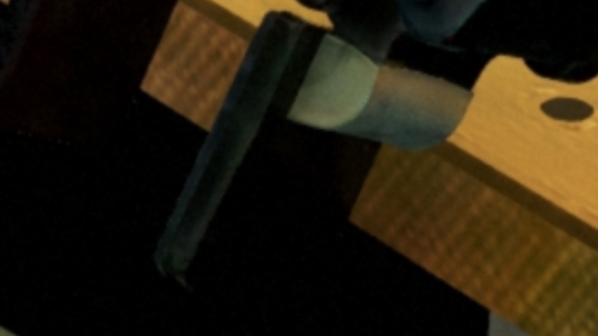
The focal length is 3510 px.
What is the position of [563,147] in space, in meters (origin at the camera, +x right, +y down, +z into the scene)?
(0.045, -0.003, 0.591)

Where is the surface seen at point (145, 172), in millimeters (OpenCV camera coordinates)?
(-68, 2, 1552)

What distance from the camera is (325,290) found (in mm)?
1705

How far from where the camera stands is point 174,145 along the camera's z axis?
156.0cm

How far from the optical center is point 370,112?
41.7cm

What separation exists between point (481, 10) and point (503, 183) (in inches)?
7.35

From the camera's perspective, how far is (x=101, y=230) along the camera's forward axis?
154.7 centimetres

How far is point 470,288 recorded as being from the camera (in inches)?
23.58

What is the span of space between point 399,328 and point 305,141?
109.0cm

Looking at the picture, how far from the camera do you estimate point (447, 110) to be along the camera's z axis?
42.3cm

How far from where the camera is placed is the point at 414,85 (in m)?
0.419

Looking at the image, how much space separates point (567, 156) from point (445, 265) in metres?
0.031

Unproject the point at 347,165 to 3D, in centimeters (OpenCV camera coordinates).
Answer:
(0.6, 0.0, 43.6)

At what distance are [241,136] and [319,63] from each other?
13 millimetres

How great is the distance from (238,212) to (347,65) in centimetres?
2.4

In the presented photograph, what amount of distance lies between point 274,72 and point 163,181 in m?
1.143

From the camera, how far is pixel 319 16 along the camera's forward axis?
2.063ft

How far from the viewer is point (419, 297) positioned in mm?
1509
